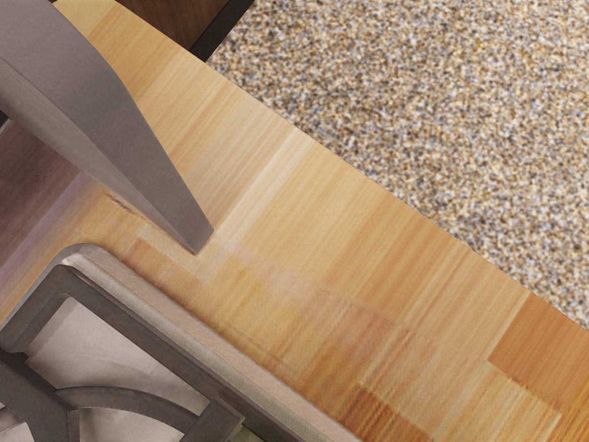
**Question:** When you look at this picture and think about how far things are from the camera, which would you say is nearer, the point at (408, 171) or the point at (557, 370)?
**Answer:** point at (557, 370)

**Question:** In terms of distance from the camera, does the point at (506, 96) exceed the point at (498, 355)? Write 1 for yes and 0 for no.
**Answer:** 1

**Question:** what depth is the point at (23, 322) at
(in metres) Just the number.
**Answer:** 0.209

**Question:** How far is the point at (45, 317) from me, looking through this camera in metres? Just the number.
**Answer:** 0.215

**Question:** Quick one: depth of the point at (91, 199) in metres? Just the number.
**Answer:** 0.239

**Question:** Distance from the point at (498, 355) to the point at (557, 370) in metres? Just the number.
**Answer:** 0.020

